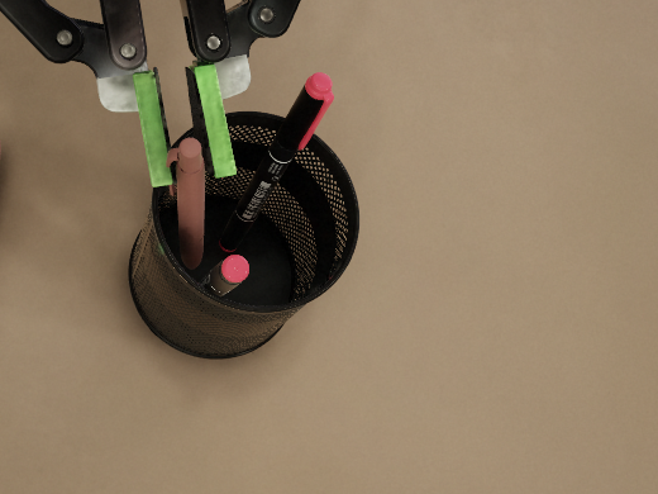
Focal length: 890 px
> What's nearer the camera in this picture, the spot at pixel <435, 152> or the dusty pink pen near <191, 251>?
In the comparison between the spot at pixel <435, 152> and the dusty pink pen near <191, 251>, the closer to the camera is the dusty pink pen near <191, 251>.
> What depth would a depth sensor at the camera report for the black pen near <271, 176>?
The black pen near <271, 176> appears at a camera distance of 37.4 cm.
> how far is the spot at pixel <490, 124> from the black pen near <271, 176> in real life
The vector from the black pen near <271, 176> to the spot at pixel <490, 124> has a length of 18.3 cm.
> What distance separates the spot at pixel <490, 124> from the camera?
In this image, the depth of the spot at pixel <490, 124> is roughly 51.0 cm.
> please estimate depth for the spot at pixel <318, 487>
The distance between the lens and the spot at pixel <318, 487> is 41.9 cm.
> What's the z-distance of the spot at pixel <644, 133> from the camera?
The camera is separated from the spot at pixel <644, 133> by 54.2 cm.
